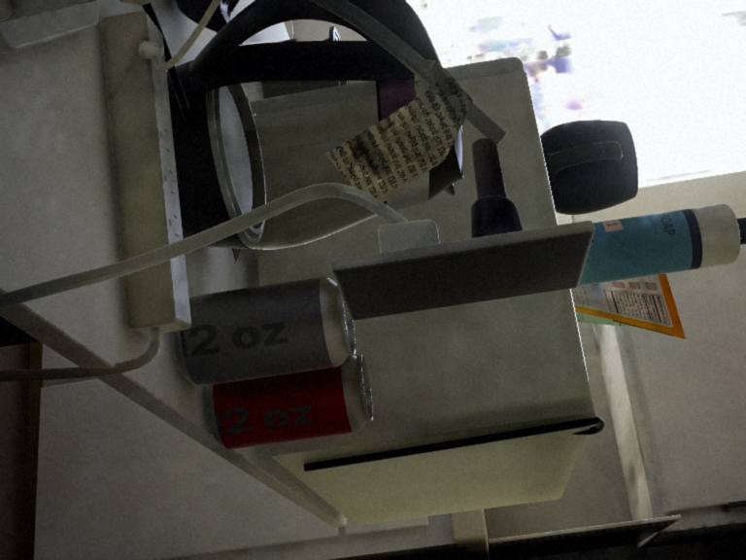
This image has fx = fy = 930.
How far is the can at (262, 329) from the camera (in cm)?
65.4
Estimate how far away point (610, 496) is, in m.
2.261
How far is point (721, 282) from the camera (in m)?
2.110
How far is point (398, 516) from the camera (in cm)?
129.4
